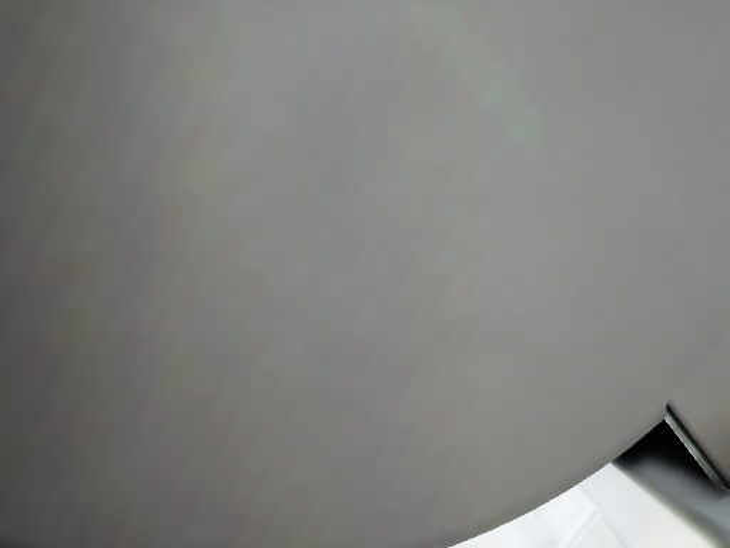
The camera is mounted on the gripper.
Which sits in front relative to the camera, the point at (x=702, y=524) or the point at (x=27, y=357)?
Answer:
the point at (x=27, y=357)
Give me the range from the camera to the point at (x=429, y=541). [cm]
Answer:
around 6.6 centimeters
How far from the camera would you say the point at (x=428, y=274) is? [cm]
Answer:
around 6.3 centimeters
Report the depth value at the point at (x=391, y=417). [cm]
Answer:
around 6.3 centimeters
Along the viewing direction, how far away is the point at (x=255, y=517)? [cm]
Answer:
around 5.9 centimeters
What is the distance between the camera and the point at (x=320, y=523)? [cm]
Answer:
around 6.2 centimeters
